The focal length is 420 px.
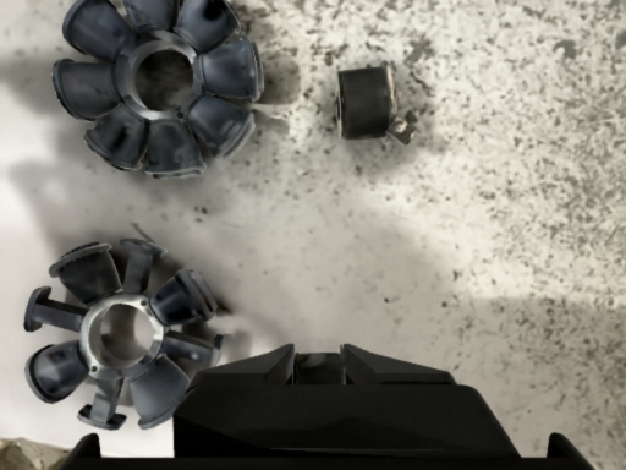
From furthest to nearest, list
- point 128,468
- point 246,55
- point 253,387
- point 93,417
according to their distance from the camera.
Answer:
point 93,417, point 246,55, point 253,387, point 128,468

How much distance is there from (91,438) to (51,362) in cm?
13.0

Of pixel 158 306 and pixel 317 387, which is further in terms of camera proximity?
pixel 158 306

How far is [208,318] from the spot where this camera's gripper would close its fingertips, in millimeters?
52

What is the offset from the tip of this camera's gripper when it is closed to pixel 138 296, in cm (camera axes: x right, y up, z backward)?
(-8.0, 2.4, -1.1)

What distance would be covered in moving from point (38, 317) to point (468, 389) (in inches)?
7.38

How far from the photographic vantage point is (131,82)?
18.9 cm

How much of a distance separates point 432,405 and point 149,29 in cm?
17.9

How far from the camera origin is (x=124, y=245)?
189 millimetres

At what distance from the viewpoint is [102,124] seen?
18.1 centimetres

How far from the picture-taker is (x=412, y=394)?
0.316 feet

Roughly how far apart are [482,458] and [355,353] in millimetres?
68

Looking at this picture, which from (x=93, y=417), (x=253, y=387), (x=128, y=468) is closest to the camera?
(x=128, y=468)

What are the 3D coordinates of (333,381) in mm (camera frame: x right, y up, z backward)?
(8, -58, -168)

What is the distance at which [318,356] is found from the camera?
0.580 feet

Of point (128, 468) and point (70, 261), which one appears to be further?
point (70, 261)

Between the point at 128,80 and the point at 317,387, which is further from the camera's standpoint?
the point at 128,80

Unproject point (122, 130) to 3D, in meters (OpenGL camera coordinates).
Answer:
(-0.081, 0.045, -0.180)

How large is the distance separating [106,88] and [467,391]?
0.582 ft

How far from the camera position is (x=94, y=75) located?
178mm

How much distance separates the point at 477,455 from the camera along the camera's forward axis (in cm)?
7.8

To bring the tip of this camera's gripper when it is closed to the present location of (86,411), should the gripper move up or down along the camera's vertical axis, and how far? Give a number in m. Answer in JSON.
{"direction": "down", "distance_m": 0.031}

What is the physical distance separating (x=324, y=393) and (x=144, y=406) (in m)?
0.128

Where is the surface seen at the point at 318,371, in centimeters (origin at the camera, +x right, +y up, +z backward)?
(0.2, -5.5, -17.0)

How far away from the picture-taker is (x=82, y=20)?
0.176 m

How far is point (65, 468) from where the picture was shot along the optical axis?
0.076 meters

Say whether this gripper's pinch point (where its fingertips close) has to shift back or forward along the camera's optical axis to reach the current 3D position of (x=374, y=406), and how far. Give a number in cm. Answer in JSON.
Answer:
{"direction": "back", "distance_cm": 8.5}
